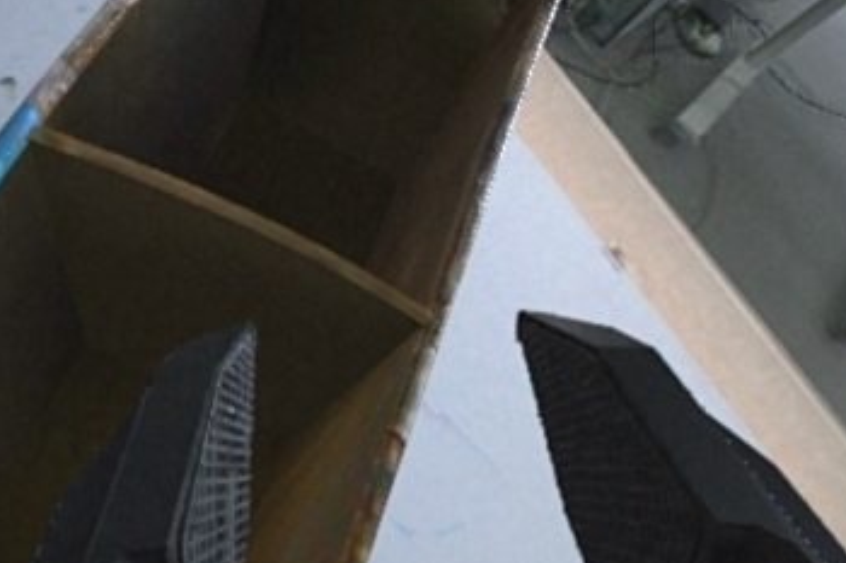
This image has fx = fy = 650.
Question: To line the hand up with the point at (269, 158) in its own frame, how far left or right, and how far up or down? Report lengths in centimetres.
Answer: Left by 3.7 cm / down by 4.6 cm.

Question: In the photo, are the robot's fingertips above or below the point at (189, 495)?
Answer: Above.

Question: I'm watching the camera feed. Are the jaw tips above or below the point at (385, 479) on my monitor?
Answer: Above.

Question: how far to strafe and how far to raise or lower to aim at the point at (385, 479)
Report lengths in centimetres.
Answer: Right by 0.4 cm / down by 4.3 cm.

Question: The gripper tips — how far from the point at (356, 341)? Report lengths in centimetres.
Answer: 6.8 cm.

